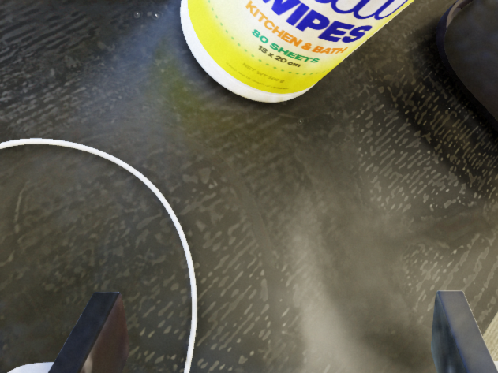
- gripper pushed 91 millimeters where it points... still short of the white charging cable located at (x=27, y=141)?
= yes
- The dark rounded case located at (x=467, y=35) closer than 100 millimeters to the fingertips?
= no
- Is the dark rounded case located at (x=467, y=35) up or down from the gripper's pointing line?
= up
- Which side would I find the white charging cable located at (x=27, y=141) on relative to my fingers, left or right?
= left
